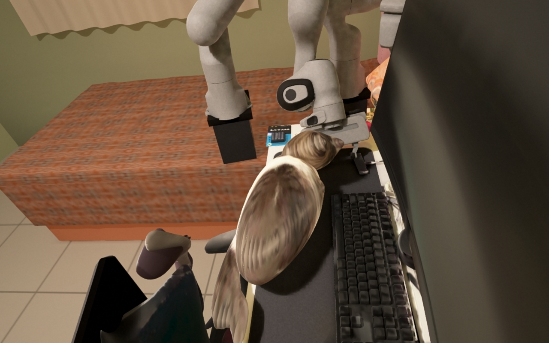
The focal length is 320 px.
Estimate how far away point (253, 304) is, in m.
0.65
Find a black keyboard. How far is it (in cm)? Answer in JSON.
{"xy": [382, 318], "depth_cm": 56.7}
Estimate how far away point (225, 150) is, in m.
1.28
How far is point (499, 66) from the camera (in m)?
0.36
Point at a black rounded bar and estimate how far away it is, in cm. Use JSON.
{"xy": [361, 163], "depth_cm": 91.8}
